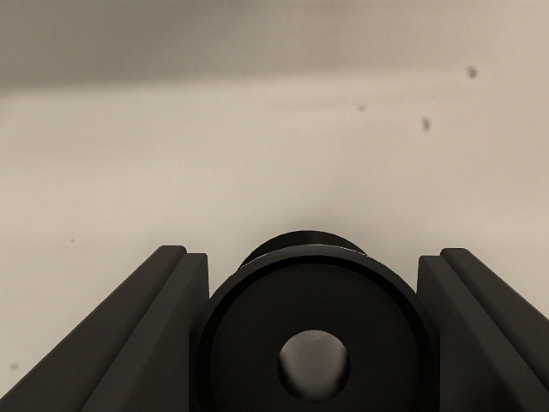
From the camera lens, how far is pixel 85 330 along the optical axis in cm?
4.8

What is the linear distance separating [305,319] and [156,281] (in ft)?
0.06

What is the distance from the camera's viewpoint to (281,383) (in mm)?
62

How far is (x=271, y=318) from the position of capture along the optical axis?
2.43 inches

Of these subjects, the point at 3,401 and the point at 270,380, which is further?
the point at 270,380

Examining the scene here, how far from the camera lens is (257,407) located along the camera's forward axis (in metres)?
0.06

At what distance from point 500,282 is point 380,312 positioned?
15mm

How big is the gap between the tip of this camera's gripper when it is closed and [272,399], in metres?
0.01

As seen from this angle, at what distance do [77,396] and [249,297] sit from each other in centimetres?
2.7

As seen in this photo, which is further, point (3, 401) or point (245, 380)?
point (245, 380)

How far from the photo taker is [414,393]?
6.1cm

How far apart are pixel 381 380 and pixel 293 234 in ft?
0.12

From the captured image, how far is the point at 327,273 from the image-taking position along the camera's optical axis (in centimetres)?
6.1

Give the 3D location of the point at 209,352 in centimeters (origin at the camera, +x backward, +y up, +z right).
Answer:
(-6.2, -1.8, -0.8)

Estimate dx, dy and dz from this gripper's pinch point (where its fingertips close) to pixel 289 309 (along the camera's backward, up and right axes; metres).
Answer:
(0.011, 0.004, -0.004)

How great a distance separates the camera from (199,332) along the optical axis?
2.33 inches

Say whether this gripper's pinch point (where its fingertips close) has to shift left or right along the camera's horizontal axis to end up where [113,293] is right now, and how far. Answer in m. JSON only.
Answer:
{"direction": "left", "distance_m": 0.023}

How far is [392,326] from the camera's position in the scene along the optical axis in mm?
61

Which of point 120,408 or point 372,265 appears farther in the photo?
point 372,265

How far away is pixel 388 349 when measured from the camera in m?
0.06

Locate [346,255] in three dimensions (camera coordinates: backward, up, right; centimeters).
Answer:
(-5.8, -0.6, 0.9)

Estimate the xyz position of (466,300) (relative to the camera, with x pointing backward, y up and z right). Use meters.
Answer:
(-0.054, -0.011, 0.021)
